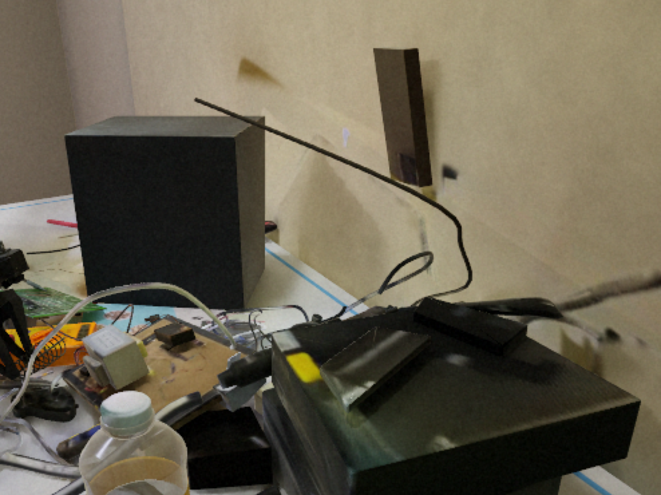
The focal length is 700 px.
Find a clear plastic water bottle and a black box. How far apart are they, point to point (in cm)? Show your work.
Clear plastic water bottle: at (131, 460), depth ≈ 46.1 cm
Black box: at (519, 420), depth ≈ 52.4 cm
Gap in the image plane ≈ 28.2 cm
Depth gap = 52.4 - 46.1 = 6.3 cm
Total distance = √(gap in the image plane² + depth gap²) = √(28.2² + 6.3²) = 28.9 cm
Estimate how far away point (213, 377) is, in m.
0.76
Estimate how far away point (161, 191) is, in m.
1.00
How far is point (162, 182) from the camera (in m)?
1.00
